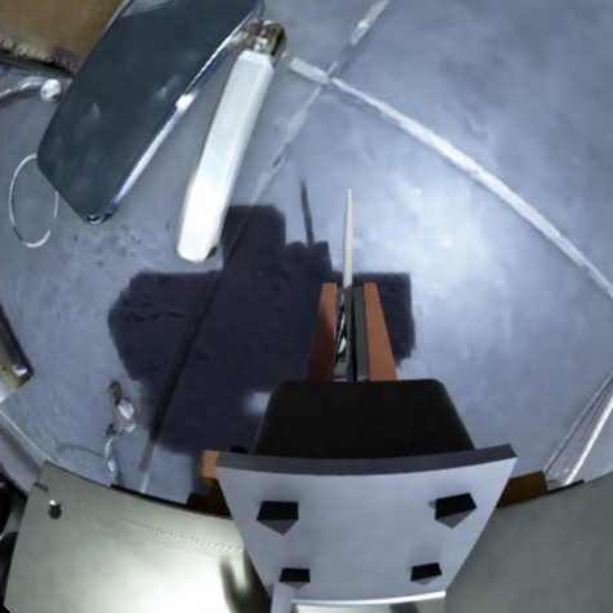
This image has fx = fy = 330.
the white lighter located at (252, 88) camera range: 4.5 in.
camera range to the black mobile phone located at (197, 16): 4.3 in.
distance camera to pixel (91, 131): 5.2 in.
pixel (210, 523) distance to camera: 1.9 in.
